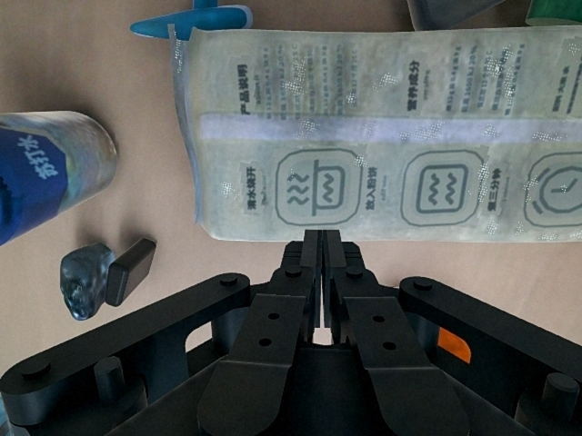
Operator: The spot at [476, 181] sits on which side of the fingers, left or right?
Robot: right
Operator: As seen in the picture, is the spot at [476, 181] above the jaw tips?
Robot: yep
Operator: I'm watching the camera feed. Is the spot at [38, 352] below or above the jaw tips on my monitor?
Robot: below
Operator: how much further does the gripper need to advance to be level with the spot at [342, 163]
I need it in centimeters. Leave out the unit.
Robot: 4.9
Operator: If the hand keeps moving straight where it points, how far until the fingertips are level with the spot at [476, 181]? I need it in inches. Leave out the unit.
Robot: 2.0
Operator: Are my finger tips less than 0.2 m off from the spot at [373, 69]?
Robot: yep
